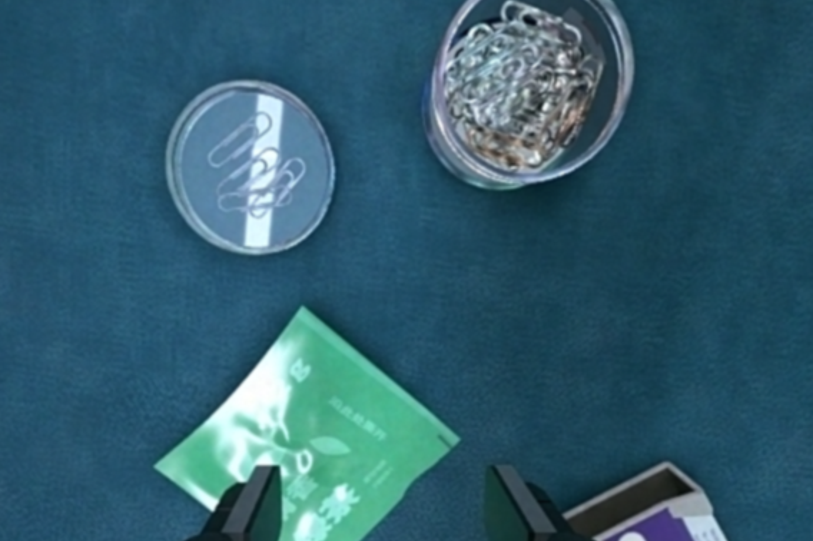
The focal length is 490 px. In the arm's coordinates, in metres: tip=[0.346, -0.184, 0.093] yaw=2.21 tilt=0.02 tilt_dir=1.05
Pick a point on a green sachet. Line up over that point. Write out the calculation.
Green sachet: at (304, 408)
Where the gripper would land: (377, 425)
Error right in the image ≈ -0.029 m
Error up in the image ≈ 0.009 m
Image right, in the arm's axes = (cos(yaw), sin(yaw)) = (cos(2.21), sin(2.21)) = (-0.597, 0.803)
Image up, in the arm's axes = (-sin(yaw), cos(yaw)) = (-0.803, -0.597)
Move = error right × image right + error up × image up = -0.029 × (-0.597, 0.803) + 0.009 × (-0.803, -0.597) = (0.010, -0.029) m
Target = tip + move = (0.346, -0.184) + (0.010, -0.029) = (0.356, -0.213) m
Distance to move = √(0.010² + (-0.029)²) = 0.031 m
Lined up already (within 0.02 m)? 0.031 ≥ 0.02, so no
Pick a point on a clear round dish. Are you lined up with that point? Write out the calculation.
Clear round dish: at (216, 125)
Where the gripper would land: (377, 425)
Error right in the image ≈ -0.059 m
Error up in the image ≈ 0.116 m
Image right, in the arm's axes = (cos(yaw), sin(yaw)) = (cos(2.21), sin(2.21)) = (-0.597, 0.803)
Image up, in the arm's axes = (-sin(yaw), cos(yaw)) = (-0.803, -0.597)
Move = error right × image right + error up × image up = -0.059 × (-0.597, 0.803) + 0.116 × (-0.803, -0.597) = (-0.058, -0.117) m
Target = tip + move = (0.346, -0.184) + (-0.058, -0.117) = (0.288, -0.301) m
Distance to move = √((-0.058)² + (-0.117)²) = 0.131 m
Lined up (within 0.02 m)? 0.131 ≥ 0.02, so no
